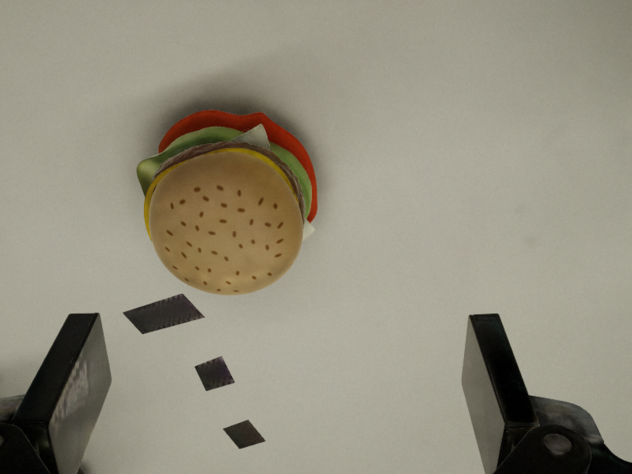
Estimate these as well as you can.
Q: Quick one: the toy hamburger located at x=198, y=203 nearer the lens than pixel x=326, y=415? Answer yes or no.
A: Yes.
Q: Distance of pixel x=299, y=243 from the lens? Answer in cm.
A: 30.4
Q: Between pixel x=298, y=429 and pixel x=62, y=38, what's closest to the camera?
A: pixel x=62, y=38
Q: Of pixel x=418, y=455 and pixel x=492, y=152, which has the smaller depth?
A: pixel x=492, y=152
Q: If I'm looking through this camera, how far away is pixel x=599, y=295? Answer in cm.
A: 37.8
